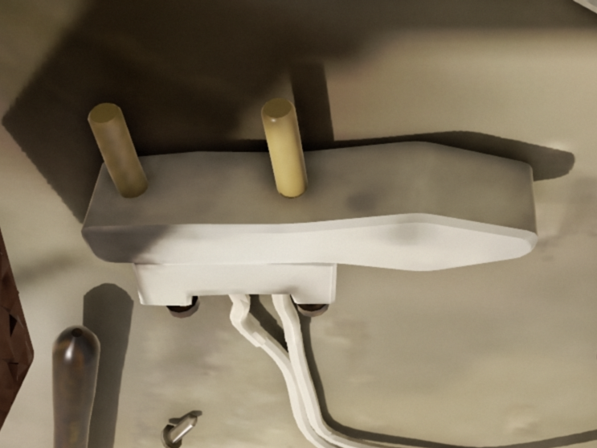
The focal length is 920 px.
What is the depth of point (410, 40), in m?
0.106
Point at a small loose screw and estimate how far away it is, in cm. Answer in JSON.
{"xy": [170, 431], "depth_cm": 19.4}
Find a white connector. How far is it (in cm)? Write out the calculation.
Position in the image: (197, 248)
Edge pixels: (87, 210), (535, 204)
Apparent size = sqrt((535 - 87)^2 + (210 - 204)^2) = 448 px
Actual size ≈ 5.7 cm
Distance from the camera = focal length * actual size / apparent size = 920 * 5.7 / 448 = 11.7 cm
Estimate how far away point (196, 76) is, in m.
0.111
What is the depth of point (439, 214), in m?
0.114
